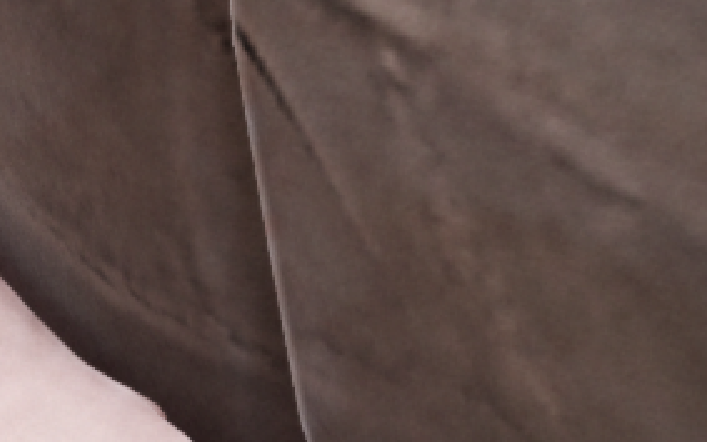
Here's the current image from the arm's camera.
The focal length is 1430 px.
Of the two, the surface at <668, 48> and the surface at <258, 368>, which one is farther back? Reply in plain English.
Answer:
The surface at <258, 368>, I'd say.
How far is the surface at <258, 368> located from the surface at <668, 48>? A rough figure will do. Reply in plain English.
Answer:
Estimated: 18cm.
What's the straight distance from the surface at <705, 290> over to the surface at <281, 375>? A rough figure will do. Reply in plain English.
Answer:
roughly 17cm
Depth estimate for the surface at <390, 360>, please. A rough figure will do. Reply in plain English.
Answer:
It's roughly 30cm from the lens.
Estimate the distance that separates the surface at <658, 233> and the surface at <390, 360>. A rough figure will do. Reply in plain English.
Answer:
Close to 8cm.
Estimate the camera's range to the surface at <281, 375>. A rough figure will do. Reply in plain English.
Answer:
It's 38cm away.
